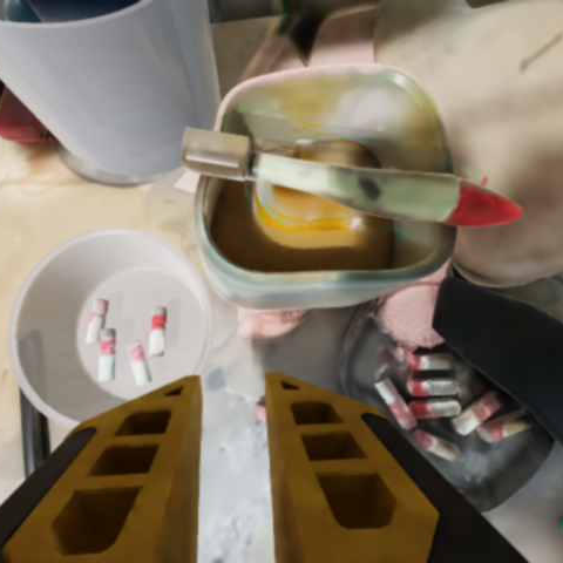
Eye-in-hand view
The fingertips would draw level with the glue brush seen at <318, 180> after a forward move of 5 cm.
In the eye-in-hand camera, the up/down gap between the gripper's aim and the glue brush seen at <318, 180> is 6 cm up.
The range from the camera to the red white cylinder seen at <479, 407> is 14 cm.
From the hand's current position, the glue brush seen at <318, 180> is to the right.
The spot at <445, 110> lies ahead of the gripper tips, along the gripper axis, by 13 cm.
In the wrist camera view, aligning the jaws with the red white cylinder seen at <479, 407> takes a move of 12 cm right and 5 cm down.
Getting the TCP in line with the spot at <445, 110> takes 13 cm right and 9 cm up.
